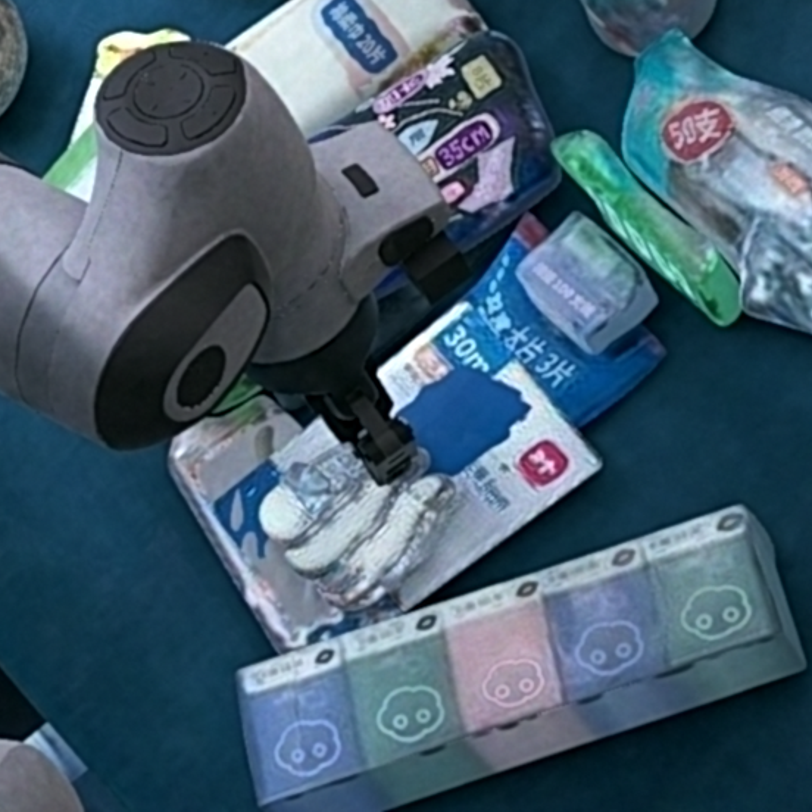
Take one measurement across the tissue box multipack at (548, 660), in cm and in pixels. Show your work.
Actual size ≈ 28.1 cm
Endpoints: (250, 760), (780, 583)
Apparent size = √((780 − 250)² + (760 − 583)²) = 559 px
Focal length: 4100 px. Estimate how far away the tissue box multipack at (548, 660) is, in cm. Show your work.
Distance from the camera = focal length × actual size / apparent size = 4100 × 28.1 / 559 = 206.1 cm
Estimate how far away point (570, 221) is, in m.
2.16
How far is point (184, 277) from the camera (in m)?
1.82
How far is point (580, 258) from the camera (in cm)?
214.7
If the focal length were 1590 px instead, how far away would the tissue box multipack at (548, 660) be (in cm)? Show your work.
Distance from the camera = focal length × actual size / apparent size = 1590 × 28.1 / 559 = 79.9 cm
